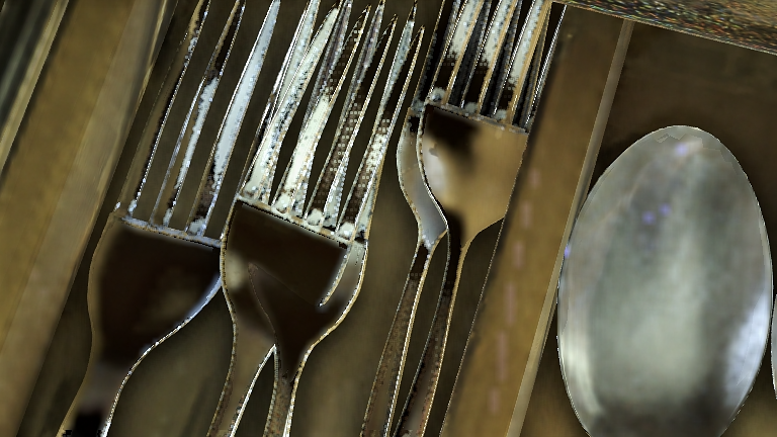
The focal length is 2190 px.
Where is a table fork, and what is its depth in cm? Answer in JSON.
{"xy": [452, 142], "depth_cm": 42.6}
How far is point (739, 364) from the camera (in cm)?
41.1
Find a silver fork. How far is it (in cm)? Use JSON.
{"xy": [281, 311], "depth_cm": 41.3}
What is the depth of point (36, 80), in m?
0.417
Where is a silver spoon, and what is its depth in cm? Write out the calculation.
Pixel: (631, 336)
Edge pixels: (558, 281), (772, 281)
Apparent size = 772 - 558 = 214 px
Physical size ~ 4.1 cm
Depth = focal length * physical size / apparent size = 2190 * 4.1 / 214 = 42.0 cm
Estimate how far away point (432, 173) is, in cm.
41.9
